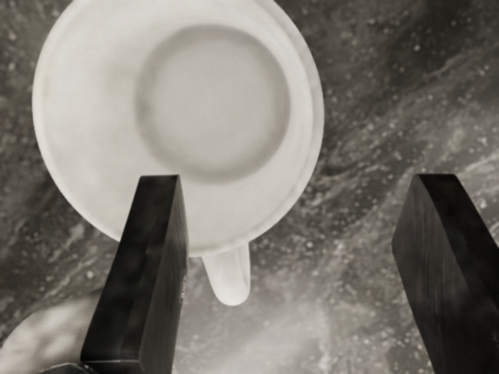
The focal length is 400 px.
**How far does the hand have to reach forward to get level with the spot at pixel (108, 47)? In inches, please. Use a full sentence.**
For the fingertips to be even with the spot at pixel (108, 47), the arm must advance 3 inches.

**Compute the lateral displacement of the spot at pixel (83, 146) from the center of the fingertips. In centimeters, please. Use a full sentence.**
The left/right displacement of the spot at pixel (83, 146) relative to the tool tip is 6 centimeters to the left.

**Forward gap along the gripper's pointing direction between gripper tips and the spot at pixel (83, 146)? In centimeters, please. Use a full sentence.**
In the pointing direction, the distance still to close between the jaws and the spot at pixel (83, 146) is 5 centimeters.

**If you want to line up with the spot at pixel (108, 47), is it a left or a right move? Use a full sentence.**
In the photo, the spot at pixel (108, 47) is found to the left of the gripper.

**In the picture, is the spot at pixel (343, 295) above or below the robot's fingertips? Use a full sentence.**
In the picture, the spot at pixel (343, 295) is below the robot's fingertips.

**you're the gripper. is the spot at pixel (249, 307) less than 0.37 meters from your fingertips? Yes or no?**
yes

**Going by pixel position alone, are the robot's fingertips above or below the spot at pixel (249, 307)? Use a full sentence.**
The robot's fingertips appear above the spot at pixel (249, 307) in the photo.

